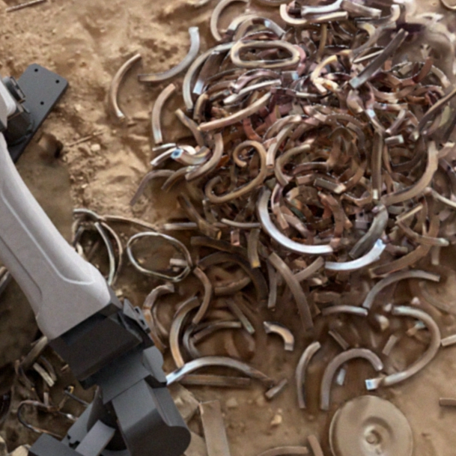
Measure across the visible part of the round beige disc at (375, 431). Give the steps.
Actual size ≈ 9.5 cm
Endpoints: (329, 431), (411, 431)
Apparent size = 411 - 329 = 82 px
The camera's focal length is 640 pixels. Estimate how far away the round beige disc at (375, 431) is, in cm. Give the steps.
Depth = focal length × actual size / apparent size = 640 × 9.5 / 82 = 74.1 cm
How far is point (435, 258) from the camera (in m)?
0.806
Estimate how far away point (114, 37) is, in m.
0.970
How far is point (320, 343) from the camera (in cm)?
79.4
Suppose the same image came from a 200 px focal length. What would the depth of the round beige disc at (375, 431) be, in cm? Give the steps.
Depth = focal length × actual size / apparent size = 200 × 9.5 / 82 = 23.2 cm
